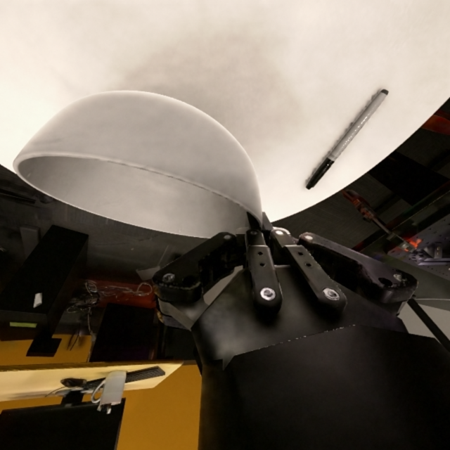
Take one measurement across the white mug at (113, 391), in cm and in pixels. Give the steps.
Real span ≈ 12.7 cm
Endpoints: (101, 381), (121, 399)
Apparent span = √((121 − 101)² + (399 − 381)²) = 27 px
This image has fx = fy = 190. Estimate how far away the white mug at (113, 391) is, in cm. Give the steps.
Depth = focal length × real span ÷ apparent span = 190 × 12.7 ÷ 27 = 89.4 cm
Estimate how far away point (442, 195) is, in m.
0.340
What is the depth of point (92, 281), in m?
1.625
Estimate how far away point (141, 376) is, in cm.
104.3
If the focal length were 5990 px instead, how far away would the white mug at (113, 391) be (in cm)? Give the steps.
Depth = focal length × real span ÷ apparent span = 5990 × 12.7 ÷ 27 = 2817.5 cm
